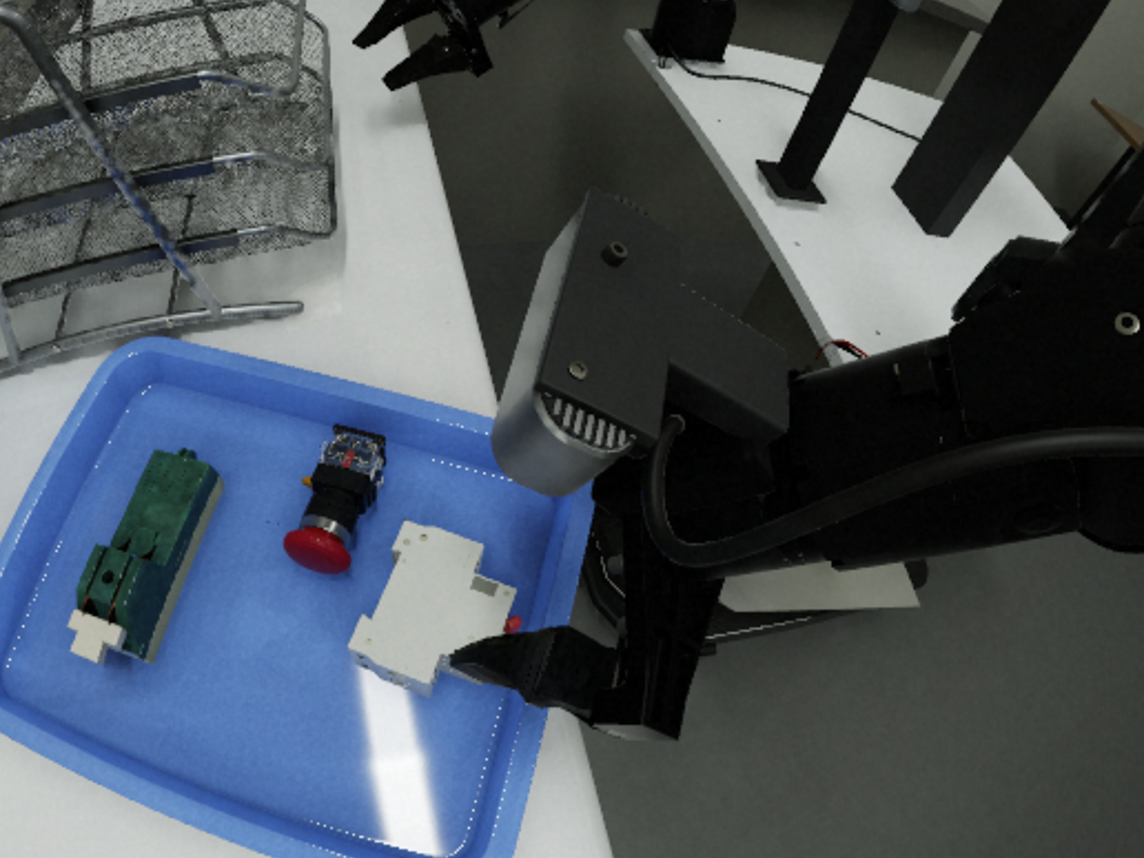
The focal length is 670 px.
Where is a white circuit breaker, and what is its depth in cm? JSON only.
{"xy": [435, 584], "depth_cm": 32.3}
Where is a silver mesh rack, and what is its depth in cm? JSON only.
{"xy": [87, 127], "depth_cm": 25.2}
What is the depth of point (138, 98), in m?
0.256
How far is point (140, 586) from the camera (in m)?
0.295
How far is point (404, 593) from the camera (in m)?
0.319
